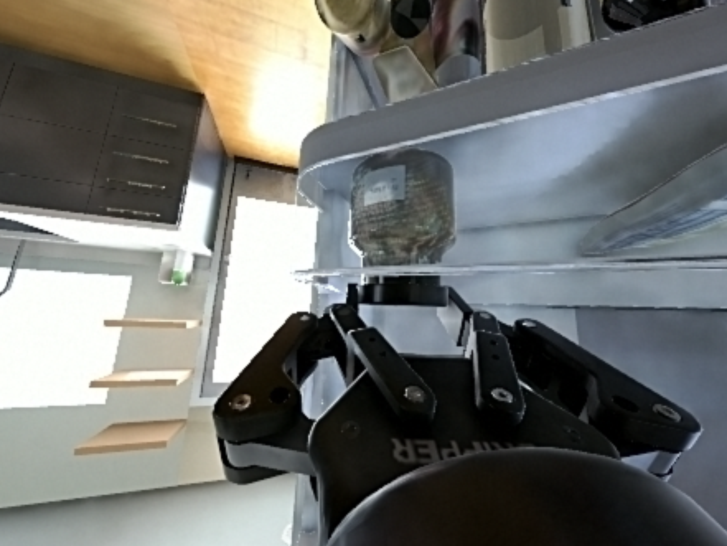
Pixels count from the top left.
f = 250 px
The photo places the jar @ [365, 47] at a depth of 9.7 inches.
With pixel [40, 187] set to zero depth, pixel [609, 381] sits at -42.4 inches.
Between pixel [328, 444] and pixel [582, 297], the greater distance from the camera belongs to pixel [582, 297].
